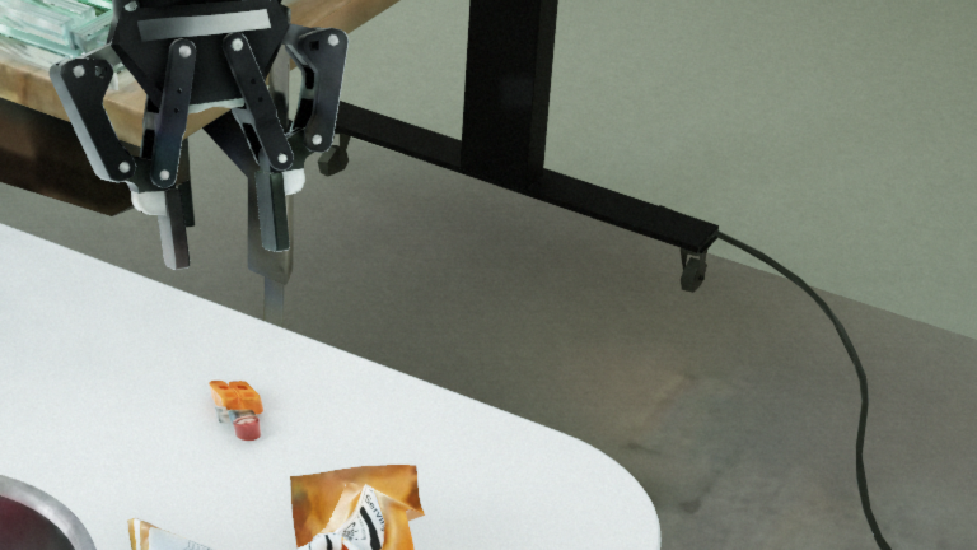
how wide is the small orange toy at (235, 400), more than 1 cm? True or false? Answer: true
Estimate depth: the small orange toy at (235, 400). Answer: 91.6 cm
